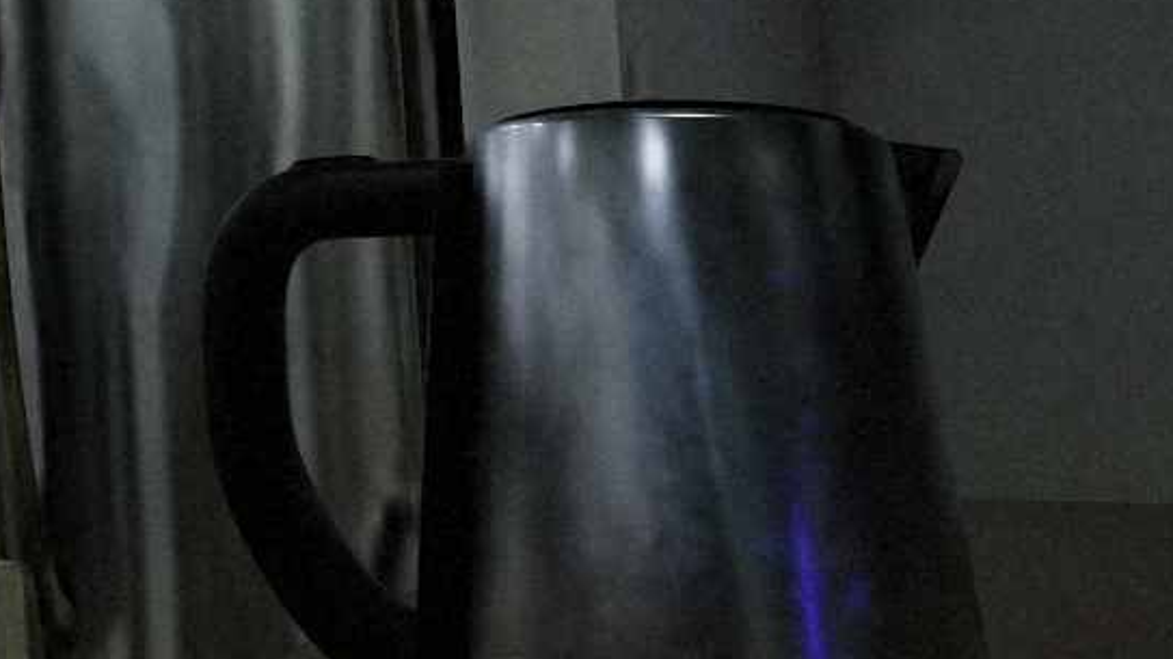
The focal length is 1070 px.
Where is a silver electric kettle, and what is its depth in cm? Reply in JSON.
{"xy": [672, 310], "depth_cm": 22.4}
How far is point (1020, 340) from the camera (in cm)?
124.6
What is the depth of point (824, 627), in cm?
21.7
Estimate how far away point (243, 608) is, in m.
0.77
